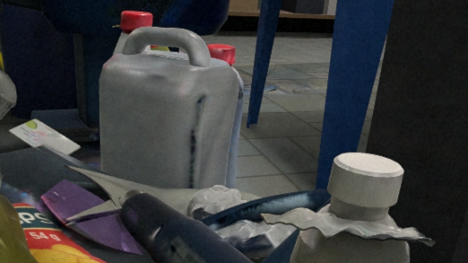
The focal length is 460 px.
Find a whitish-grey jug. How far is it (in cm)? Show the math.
Location: (145, 104)
Edge pixels: (99, 97), (233, 117)
Size in the image = sqrt((233 - 99)^2 + (117 - 97)^2) = 135 px
Real size ≈ 19.2 cm
Distance from the camera = focal length * real size / size in the image = 460 * 19.2 / 135 = 65.4 cm
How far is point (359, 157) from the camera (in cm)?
31.2
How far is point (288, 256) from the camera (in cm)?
40.0
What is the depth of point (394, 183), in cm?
28.9
